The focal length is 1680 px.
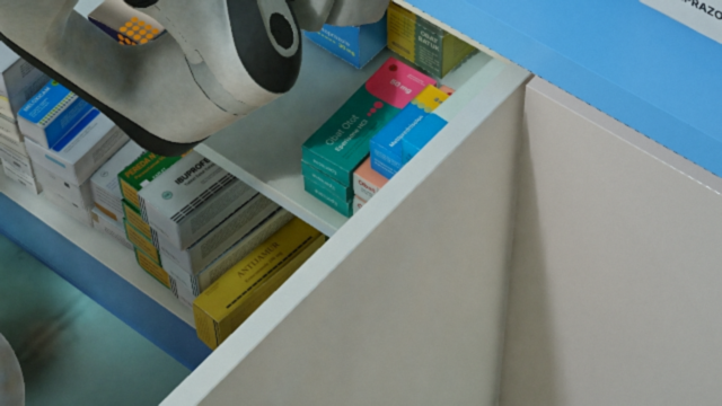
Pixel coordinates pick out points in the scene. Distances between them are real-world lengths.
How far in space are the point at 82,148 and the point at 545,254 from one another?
799 mm

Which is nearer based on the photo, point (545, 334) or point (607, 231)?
point (607, 231)

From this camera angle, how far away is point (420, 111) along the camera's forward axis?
1522 millimetres

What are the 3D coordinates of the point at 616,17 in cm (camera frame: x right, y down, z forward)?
(17.7, -12.8, 116.0)

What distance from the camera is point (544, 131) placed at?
1.22 metres

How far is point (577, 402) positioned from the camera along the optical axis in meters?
1.44

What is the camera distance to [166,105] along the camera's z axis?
142.3 centimetres

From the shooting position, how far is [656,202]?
118.5 centimetres

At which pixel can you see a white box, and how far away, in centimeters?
[78, 155], 195.3 centimeters

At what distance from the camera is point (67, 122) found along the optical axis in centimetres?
196.5

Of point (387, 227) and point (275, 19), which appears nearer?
point (387, 227)

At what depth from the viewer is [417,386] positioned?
4.415ft

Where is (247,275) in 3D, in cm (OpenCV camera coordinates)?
(-12.9, 8.3, 190.5)

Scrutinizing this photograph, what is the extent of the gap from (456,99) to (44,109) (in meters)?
0.65

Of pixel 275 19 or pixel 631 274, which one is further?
pixel 275 19

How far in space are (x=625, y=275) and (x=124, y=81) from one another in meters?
0.46

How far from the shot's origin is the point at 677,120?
110.3 cm

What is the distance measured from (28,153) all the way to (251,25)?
693mm
